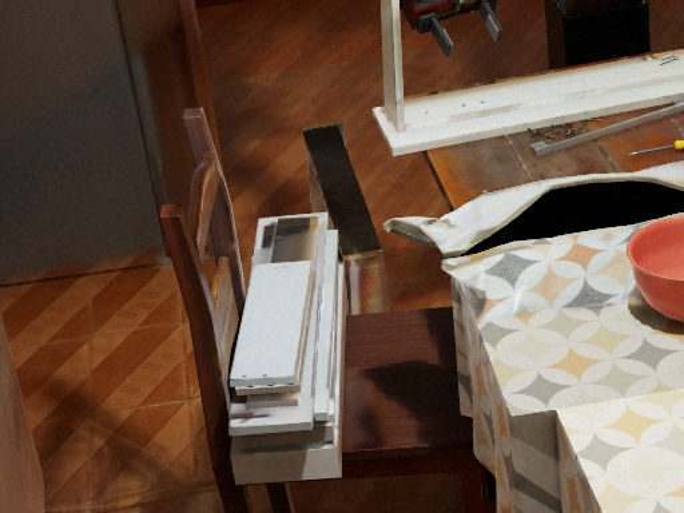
(1) How much distance separates the camera from pixel 609,211?
a: 1.19 m
b: 0.55 m
c: 2.59 m
d: 5.65 m
Solution: c
(2) The white board @ 266,301 — depth?
a: 2.86 m
b: 5.83 m
Solution: a
(3) what's the gap in depth from pixel 488,339 to pixel 135,509
a: 3.98 m
b: 1.10 m
c: 2.09 m
d: 0.57 m
Solution: b
(4) I'm trying to tell which is farther from the camera, pixel 448,283 or pixel 627,448.
a: pixel 448,283
b: pixel 627,448
Solution: a
(5) From where this photo was taken, how far away is pixel 246,160?
a: 3.28 m
b: 2.27 m
c: 1.58 m
d: 4.73 m
Solution: d
(6) So how far is pixel 609,211 from the white board @ 266,301?
a: 0.58 m
b: 0.28 m
c: 1.21 m
Solution: a
(7) Is the separation between pixel 494,123 and the camera under 1.4 m?
a: No
b: Yes
Solution: a
